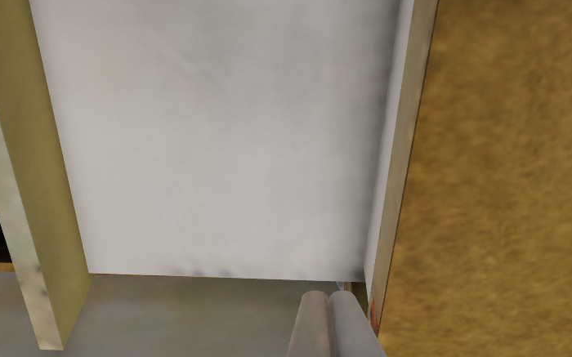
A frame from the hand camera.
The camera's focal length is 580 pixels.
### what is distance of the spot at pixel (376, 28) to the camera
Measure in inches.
13.0 in

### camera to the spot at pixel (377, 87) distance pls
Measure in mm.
352 mm

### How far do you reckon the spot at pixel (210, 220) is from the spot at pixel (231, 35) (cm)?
13.9 cm

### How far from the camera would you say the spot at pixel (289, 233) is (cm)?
41.9 cm

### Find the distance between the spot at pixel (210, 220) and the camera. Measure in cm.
41.3 cm

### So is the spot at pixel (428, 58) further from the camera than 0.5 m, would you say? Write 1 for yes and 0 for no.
0

